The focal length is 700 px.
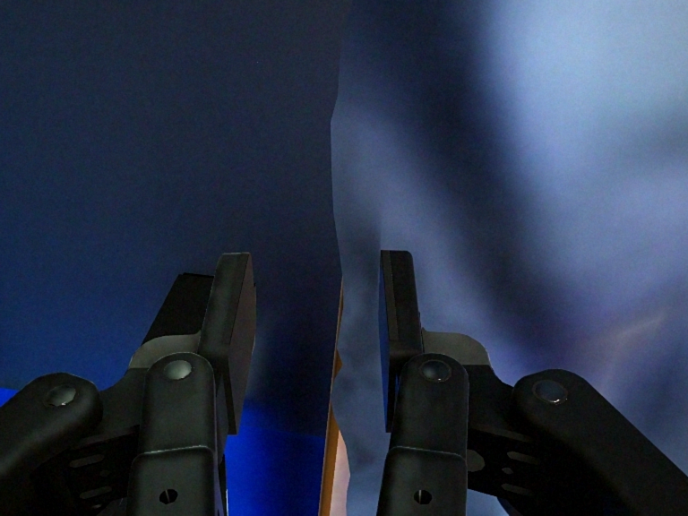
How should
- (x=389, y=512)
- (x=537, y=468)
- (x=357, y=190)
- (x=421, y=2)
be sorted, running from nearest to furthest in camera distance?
1. (x=389, y=512)
2. (x=537, y=468)
3. (x=421, y=2)
4. (x=357, y=190)

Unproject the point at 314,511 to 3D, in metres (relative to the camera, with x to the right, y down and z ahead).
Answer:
(-0.048, 0.420, 1.162)

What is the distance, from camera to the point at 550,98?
144 mm

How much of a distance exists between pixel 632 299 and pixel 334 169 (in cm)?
7.7

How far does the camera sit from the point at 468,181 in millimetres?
158

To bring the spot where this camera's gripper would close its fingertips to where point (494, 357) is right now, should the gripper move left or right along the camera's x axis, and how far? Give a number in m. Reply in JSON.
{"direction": "right", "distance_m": 0.046}

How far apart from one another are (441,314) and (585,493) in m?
0.066

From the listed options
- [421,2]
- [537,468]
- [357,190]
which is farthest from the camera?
[357,190]

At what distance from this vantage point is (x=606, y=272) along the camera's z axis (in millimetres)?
163

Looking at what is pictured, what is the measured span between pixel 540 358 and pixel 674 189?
2.12 inches

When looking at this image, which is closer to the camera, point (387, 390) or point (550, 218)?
point (387, 390)

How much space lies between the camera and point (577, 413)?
0.112 m

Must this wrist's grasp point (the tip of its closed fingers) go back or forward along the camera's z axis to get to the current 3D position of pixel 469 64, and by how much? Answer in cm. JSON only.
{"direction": "back", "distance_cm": 2.4}

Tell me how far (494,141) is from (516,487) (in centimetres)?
7.1

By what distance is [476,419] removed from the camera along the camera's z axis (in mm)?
118

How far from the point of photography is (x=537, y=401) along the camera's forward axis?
0.114m

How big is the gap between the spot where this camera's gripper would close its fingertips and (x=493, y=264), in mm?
43

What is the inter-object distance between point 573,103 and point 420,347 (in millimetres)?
60

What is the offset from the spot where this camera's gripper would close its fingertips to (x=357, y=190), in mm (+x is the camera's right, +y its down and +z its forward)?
(10, -22, -3)

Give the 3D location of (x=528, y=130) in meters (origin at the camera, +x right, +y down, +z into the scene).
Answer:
(0.039, -0.027, 0.148)

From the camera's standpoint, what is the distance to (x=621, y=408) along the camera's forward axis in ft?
0.621

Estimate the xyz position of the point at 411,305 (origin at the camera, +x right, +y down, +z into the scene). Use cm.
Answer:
(1.4, 0.9, 14.0)

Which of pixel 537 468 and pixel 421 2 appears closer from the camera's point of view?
pixel 537 468

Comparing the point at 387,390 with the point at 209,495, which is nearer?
the point at 209,495

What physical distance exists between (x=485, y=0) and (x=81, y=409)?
0.105 m

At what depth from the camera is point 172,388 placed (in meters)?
0.118

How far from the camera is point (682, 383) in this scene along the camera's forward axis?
0.592 feet
